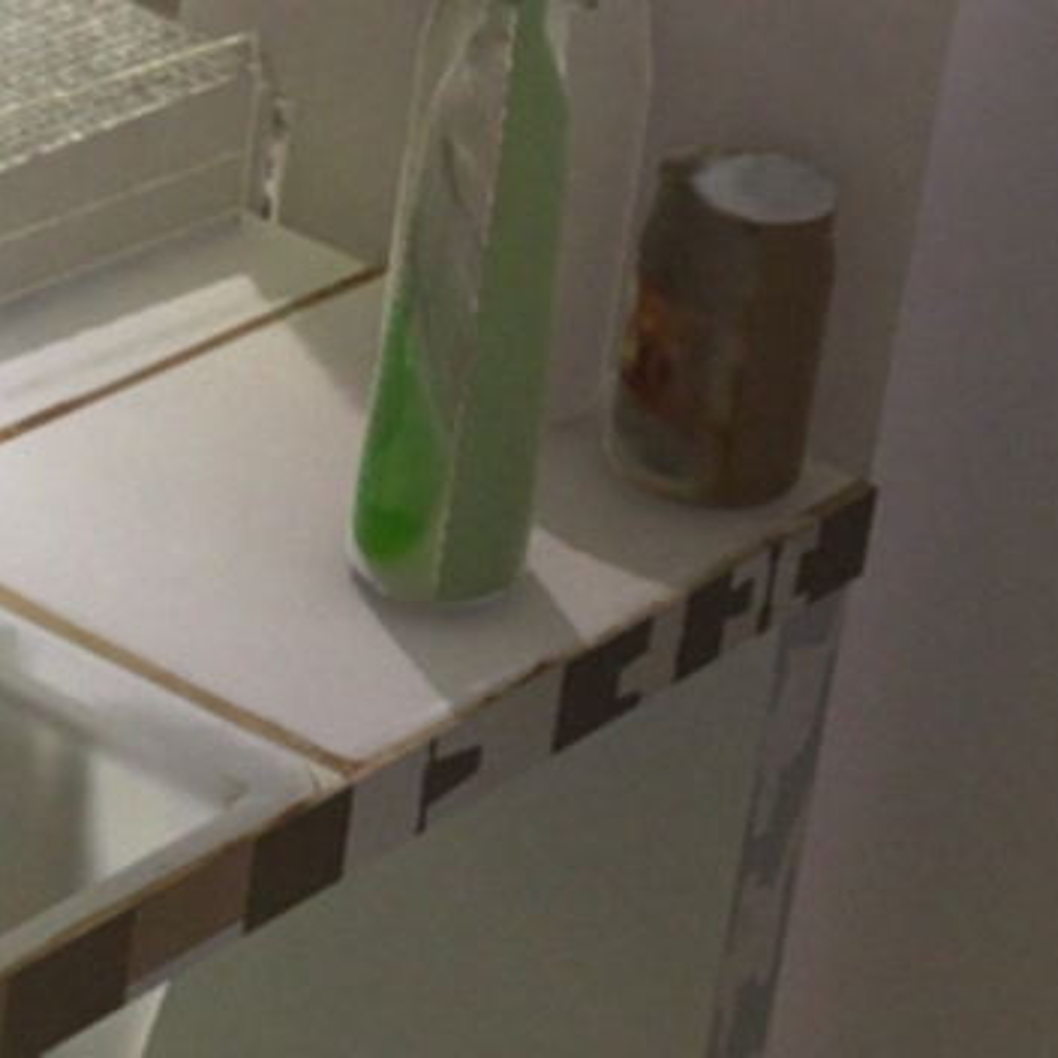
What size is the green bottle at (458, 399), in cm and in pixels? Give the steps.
True span ≈ 22.0 cm
Endpoints: (429, 606), (510, 42)
Span in pixels = √((510 - 429)² + (606 - 42)²) = 570 px
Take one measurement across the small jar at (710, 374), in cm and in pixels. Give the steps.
True span ≈ 8.0 cm
Endpoints: (616, 359), (817, 391)
Span in pixels = √((817 - 616)² + (391 - 359)²) = 204 px
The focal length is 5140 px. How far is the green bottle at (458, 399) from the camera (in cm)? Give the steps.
Depth = focal length · true span / span in pixels = 5140 · 22.0 / 570 = 198.4 cm
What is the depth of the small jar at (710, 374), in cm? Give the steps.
Depth = focal length · true span / span in pixels = 5140 · 8.0 / 204 = 201.6 cm
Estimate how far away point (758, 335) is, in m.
1.993
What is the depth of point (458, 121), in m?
1.855
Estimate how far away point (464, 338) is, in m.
1.877
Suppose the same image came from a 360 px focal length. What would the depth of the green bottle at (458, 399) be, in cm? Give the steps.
Depth = focal length · true span / span in pixels = 360 · 22.0 / 570 = 13.9 cm
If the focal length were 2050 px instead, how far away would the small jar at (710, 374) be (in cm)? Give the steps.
Depth = focal length · true span / span in pixels = 2050 · 8.0 / 204 = 80.4 cm
